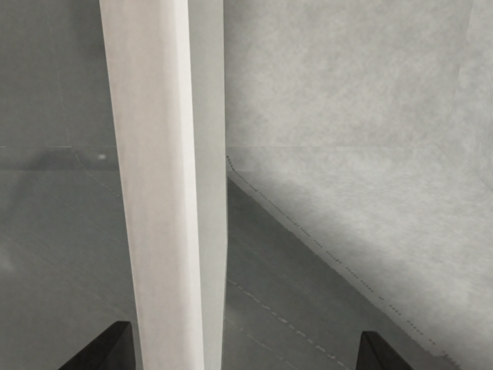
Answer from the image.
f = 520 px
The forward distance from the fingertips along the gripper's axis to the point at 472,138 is 351 mm.
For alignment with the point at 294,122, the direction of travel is right.
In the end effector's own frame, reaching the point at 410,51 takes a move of 125 mm to the right, 26 mm down and 367 mm forward.
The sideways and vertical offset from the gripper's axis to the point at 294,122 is 31 mm to the right and 89 mm down.
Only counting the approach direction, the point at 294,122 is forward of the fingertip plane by 363 mm.
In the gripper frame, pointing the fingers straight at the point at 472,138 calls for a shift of 185 mm to the right and 98 mm down.
